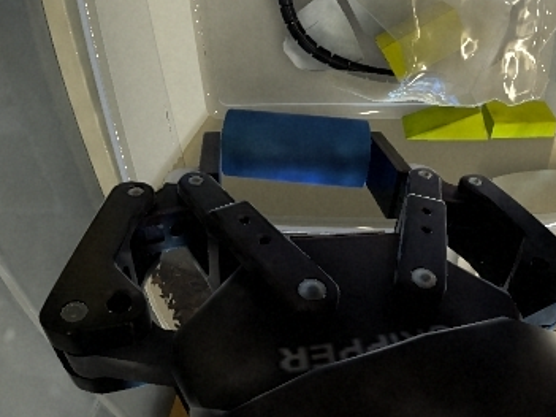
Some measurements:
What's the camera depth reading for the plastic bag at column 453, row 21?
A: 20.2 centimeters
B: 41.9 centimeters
A
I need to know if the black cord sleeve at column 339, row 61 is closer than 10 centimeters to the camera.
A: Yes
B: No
B
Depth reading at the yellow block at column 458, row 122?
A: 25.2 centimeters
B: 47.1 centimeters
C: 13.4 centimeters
A
